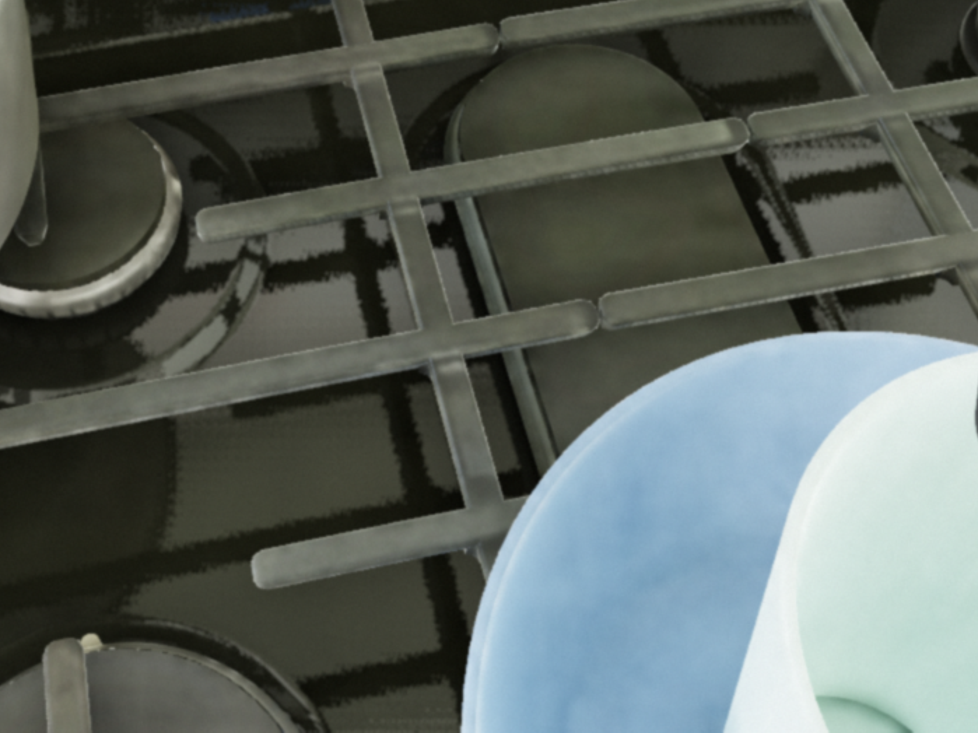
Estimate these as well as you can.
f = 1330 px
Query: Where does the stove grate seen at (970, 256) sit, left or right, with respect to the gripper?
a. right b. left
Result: a
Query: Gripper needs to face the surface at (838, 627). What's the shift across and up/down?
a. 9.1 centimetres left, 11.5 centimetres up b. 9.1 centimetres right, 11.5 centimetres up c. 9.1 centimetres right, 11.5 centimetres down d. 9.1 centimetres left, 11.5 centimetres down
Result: c
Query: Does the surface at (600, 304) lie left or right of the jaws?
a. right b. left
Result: a
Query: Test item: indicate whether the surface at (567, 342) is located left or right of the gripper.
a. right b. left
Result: a
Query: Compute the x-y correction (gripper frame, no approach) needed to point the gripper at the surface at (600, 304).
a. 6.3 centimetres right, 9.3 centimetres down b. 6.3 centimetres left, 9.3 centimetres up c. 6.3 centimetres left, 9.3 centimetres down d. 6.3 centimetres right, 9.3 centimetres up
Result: a
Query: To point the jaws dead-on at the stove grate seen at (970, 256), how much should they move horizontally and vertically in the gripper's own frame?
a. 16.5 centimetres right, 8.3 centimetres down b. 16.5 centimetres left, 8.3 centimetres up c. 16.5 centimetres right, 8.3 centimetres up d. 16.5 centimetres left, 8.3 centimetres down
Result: a
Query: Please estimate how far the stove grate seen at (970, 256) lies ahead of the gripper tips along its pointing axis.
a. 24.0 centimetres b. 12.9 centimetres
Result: a
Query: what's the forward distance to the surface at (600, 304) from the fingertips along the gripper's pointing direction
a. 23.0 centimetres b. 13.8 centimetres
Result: a
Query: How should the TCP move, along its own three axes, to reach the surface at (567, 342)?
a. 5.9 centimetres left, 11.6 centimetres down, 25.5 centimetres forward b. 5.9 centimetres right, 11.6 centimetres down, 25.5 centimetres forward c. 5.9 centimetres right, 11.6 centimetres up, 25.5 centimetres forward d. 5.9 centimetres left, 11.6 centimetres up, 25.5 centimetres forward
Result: b
